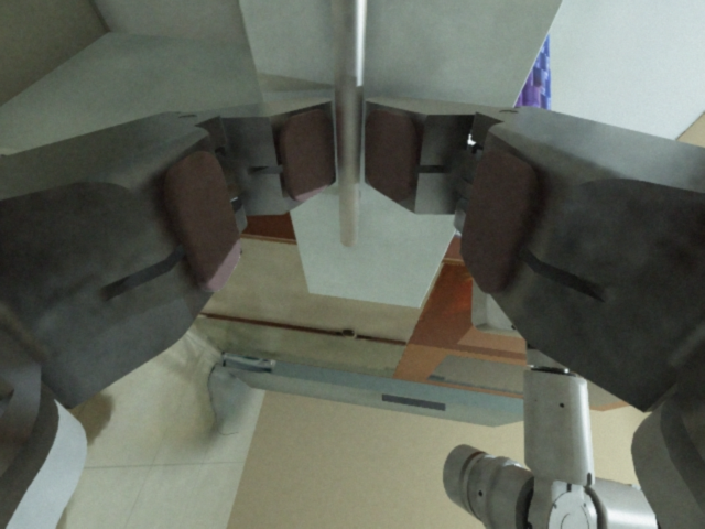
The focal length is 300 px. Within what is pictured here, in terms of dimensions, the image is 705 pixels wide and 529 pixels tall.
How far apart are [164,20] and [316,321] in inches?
34.45

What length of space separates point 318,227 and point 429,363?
3.601 ft

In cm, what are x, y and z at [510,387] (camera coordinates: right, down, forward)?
(67.7, 52.6, 127.3)

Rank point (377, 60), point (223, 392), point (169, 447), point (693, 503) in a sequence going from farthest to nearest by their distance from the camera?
point (223, 392), point (169, 447), point (377, 60), point (693, 503)

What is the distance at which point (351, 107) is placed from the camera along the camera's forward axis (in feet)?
0.34

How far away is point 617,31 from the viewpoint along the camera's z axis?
1.940ft

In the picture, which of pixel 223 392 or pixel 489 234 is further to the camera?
pixel 223 392

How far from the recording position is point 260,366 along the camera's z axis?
1536 mm

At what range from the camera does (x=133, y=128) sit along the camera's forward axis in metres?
0.07

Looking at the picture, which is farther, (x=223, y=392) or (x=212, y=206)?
(x=223, y=392)

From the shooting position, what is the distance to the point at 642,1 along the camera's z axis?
0.55 metres

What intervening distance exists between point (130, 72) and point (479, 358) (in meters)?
1.25

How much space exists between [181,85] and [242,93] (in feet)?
0.43

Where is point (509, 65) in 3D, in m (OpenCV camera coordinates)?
(0.059, -0.075, 0.112)

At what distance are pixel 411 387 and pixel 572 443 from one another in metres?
1.31

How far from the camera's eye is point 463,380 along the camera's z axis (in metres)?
1.30

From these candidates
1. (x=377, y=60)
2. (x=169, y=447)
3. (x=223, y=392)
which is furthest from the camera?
(x=223, y=392)

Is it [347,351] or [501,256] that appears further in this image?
[347,351]

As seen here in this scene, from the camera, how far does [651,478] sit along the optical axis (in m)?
0.04

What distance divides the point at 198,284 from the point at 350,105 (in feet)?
0.25

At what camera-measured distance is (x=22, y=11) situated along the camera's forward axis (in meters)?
0.56

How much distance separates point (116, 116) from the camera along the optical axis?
0.53 meters

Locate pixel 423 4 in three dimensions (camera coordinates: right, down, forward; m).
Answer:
(0.024, -0.089, 0.101)
